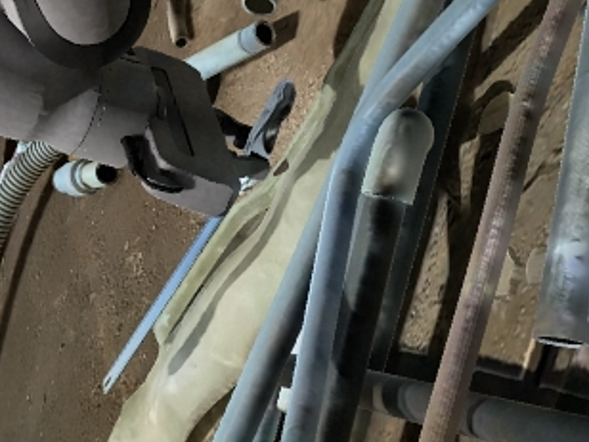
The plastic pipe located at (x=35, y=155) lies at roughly 184 cm from the camera.
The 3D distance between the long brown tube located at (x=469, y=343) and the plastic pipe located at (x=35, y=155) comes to 101 cm.
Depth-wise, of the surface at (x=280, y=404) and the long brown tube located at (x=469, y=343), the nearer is the long brown tube located at (x=469, y=343).
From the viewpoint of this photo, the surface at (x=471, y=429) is 94 cm away.
